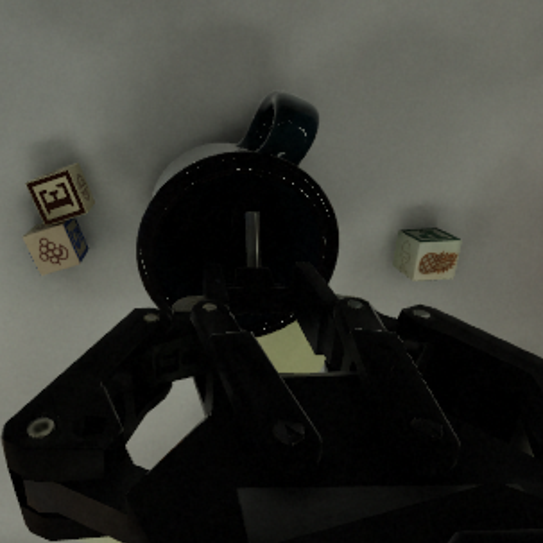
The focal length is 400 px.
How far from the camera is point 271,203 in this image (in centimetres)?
28.0

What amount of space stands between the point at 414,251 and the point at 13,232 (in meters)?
0.286

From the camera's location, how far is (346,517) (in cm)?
6.6

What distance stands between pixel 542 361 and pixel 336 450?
66mm

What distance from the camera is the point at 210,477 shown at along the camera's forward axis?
0.070 metres

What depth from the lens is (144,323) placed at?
11.1cm

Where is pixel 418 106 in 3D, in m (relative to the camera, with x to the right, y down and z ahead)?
(0.087, -0.108, 0.296)

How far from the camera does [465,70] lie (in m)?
0.295

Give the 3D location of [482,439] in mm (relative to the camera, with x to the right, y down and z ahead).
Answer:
(40, 35, 93)

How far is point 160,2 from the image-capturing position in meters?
0.232

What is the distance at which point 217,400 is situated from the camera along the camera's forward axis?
10.4 centimetres

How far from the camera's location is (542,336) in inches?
15.79

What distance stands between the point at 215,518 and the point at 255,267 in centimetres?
11.5

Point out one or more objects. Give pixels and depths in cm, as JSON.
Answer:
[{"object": "wooden block", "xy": [54, 253], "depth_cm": 24.1}]
